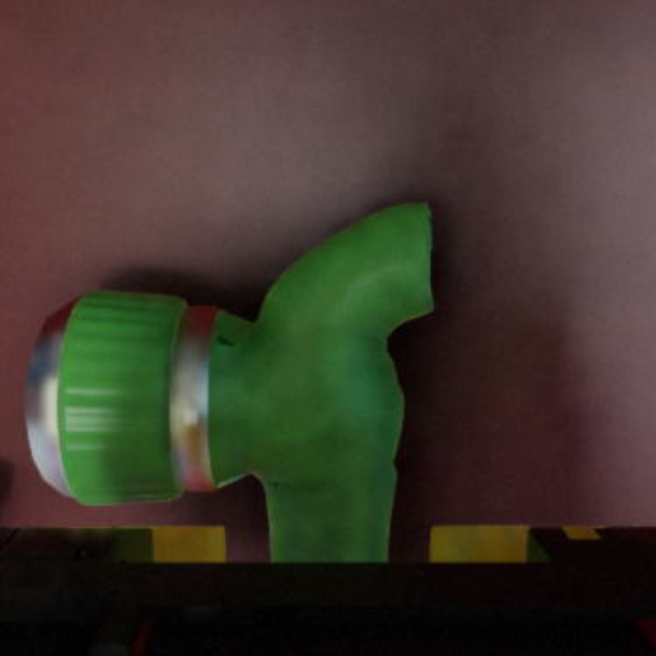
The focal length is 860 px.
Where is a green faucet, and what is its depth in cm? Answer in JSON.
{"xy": [104, 359], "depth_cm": 15.2}
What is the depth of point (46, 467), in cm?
15.6
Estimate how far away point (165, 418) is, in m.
0.15
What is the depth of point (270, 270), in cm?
18.3
